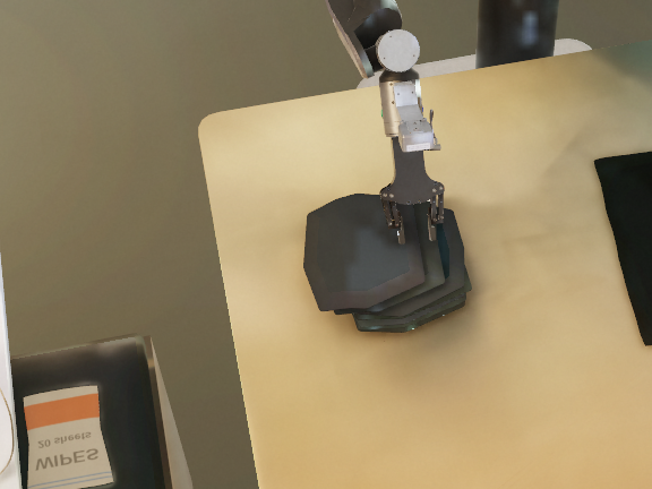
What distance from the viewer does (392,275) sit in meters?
2.45

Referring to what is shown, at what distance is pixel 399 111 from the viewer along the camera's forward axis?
2377mm

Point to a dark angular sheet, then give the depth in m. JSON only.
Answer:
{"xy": [432, 262], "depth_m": 2.469}

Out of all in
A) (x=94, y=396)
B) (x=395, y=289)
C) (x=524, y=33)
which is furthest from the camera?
(x=524, y=33)

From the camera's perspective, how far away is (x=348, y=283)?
244.1 cm

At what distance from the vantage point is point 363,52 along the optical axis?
7.913 feet

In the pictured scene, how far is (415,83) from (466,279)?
28.9cm

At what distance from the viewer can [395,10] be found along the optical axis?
246.6cm

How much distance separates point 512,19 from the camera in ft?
9.03

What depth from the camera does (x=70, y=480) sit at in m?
2.52

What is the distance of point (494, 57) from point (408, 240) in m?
0.50

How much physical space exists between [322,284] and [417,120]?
281 mm

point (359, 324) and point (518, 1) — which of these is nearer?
point (359, 324)

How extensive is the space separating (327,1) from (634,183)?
53.4 cm

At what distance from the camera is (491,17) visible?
2.77 meters

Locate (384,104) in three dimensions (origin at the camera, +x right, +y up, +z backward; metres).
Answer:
(0.082, 0.196, -2.437)

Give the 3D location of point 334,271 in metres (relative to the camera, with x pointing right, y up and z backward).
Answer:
(0.012, -0.038, -2.457)

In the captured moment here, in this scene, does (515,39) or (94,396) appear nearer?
(94,396)
